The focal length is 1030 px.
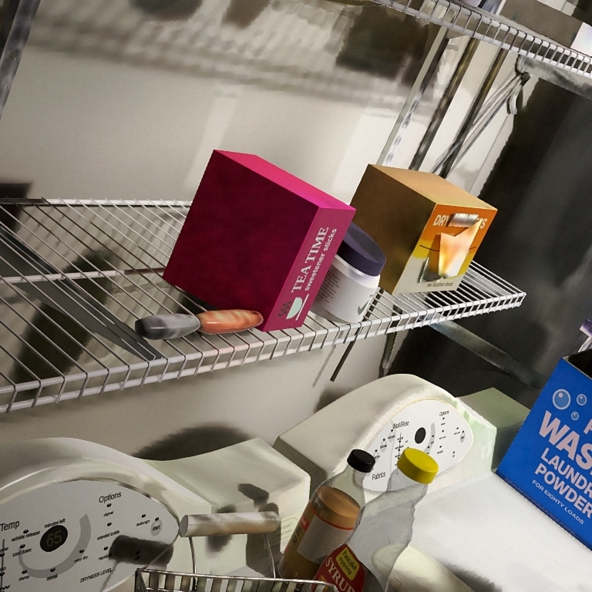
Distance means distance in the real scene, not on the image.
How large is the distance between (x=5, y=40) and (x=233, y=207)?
275 mm

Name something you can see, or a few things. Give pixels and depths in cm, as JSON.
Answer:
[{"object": "orange utensil", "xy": [212, 317], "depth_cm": 99.9}, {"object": "magenta box", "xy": [233, 238], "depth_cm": 105.3}, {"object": "basket", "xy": [237, 526], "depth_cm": 105.8}]

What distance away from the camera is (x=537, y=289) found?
6.603 feet

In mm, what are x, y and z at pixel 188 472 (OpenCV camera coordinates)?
(-129, 212, 1237)

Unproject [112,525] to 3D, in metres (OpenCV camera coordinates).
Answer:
(-0.186, 0.233, 1.046)

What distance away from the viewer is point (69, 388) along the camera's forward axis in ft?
4.663

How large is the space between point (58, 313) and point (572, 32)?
74.9cm

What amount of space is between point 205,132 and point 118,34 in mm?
239

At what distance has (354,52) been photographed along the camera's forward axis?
4.982 ft

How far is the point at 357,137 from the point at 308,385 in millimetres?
581

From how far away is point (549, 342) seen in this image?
2.005 m

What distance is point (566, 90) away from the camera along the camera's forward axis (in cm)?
226.1

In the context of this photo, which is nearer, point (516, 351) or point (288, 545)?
point (288, 545)

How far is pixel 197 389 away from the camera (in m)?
1.703

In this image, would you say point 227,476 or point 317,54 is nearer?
point 227,476

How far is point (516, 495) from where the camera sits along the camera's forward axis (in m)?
1.716

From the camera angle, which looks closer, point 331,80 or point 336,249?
point 336,249

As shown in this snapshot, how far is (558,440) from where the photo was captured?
5.526 feet
